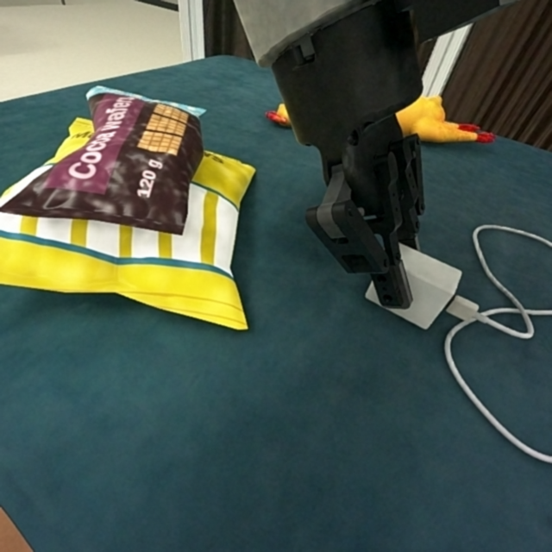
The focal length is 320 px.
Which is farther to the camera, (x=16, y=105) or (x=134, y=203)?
(x=16, y=105)

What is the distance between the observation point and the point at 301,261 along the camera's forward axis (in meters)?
0.275

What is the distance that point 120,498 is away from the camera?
15.0 cm

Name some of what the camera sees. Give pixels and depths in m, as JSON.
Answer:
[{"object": "white usb plug", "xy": [463, 306], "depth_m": 0.219}, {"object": "white usb cable", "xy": [511, 297], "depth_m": 0.265}, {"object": "white charger brick", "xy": [435, 284], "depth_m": 0.211}]

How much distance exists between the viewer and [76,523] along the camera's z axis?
143mm

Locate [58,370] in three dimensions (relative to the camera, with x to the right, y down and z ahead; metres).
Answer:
(-0.128, 0.056, 0.189)

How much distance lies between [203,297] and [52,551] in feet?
0.446

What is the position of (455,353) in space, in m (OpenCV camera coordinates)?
(0.127, 0.055, 0.227)

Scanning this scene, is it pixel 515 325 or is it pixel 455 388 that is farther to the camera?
pixel 515 325

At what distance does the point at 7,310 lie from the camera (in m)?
0.212

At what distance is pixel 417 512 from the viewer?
159mm

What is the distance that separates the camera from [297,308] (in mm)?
240

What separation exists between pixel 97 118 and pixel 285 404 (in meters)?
0.241

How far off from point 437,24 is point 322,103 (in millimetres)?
58

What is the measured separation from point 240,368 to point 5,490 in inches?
4.82

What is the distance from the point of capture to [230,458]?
0.167 meters

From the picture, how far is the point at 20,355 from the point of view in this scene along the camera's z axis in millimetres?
192

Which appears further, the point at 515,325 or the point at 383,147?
the point at 515,325
